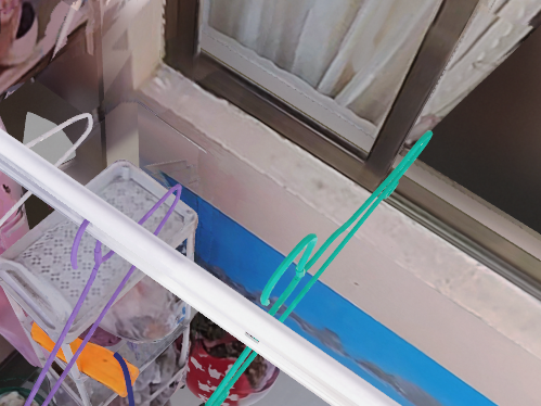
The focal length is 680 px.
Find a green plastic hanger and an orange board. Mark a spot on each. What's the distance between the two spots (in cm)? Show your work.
Green plastic hanger: pixel (300, 273), depth ≈ 56.7 cm
Orange board: pixel (111, 370), depth ≈ 137.6 cm
Gap in the image plane ≈ 33.8 cm
Depth gap = 137.6 - 56.7 = 80.9 cm
Total distance = sqrt(gap in the image plane^2 + depth gap^2) = sqrt(33.8^2 + 80.9^2) = 87.7 cm
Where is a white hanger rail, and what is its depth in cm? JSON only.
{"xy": [29, 167], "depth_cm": 61.3}
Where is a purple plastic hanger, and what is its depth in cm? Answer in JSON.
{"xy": [58, 345], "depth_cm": 73.4}
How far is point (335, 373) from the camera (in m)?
0.539
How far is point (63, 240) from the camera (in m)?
1.248
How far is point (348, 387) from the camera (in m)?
0.535
